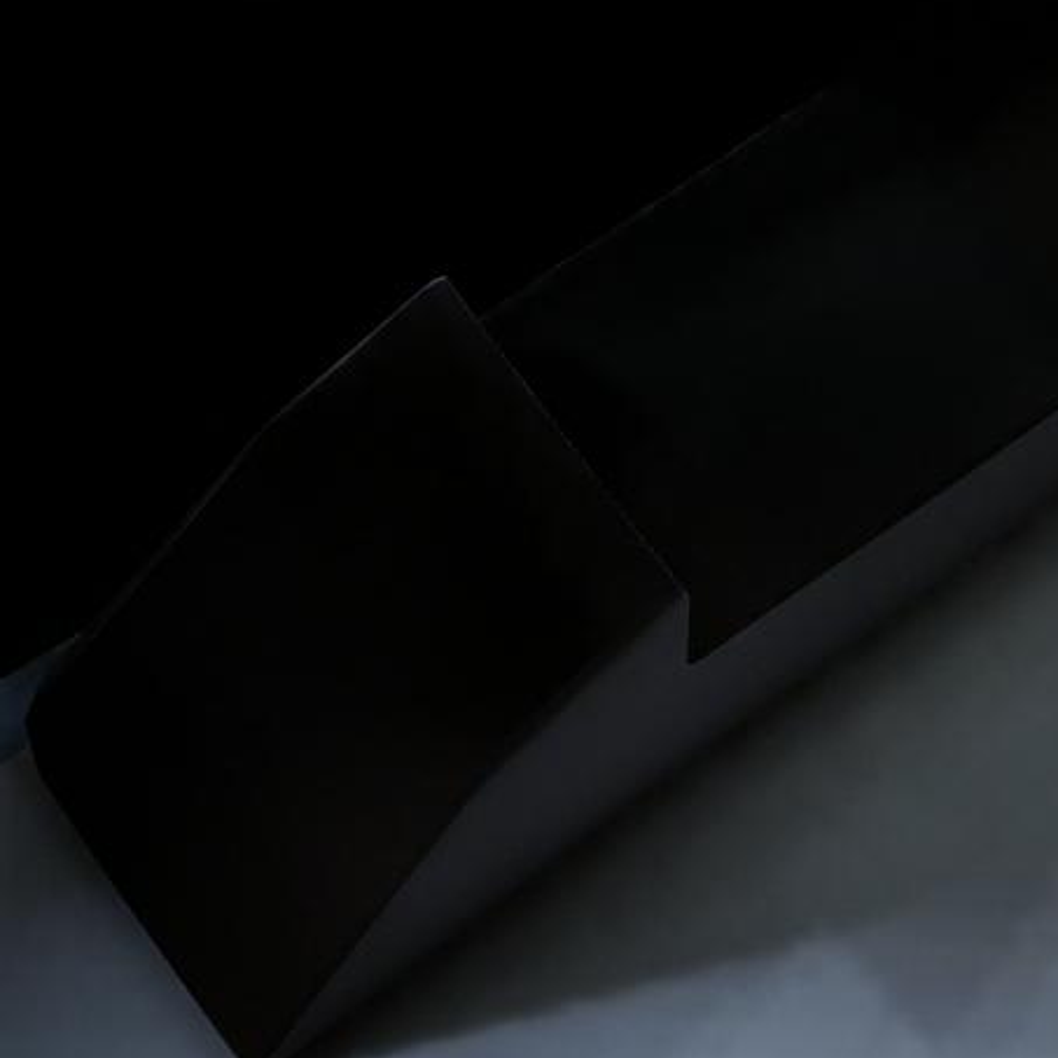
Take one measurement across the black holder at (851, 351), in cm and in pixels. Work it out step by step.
Actual span ≈ 5.2 cm
Opposite edges: (614, 228), (894, 613)
Apparent span = sqrt((894 - 614)^2 + (613 - 228)^2) = 476 px
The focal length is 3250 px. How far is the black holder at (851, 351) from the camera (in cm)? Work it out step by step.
Depth = focal length * actual span / apparent span = 3250 * 5.2 / 476 = 35.5 cm
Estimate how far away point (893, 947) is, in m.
0.344
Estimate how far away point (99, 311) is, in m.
0.341
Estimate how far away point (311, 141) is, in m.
0.344
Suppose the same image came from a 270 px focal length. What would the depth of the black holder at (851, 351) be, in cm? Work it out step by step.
Depth = focal length * actual span / apparent span = 270 * 5.2 / 476 = 2.9 cm
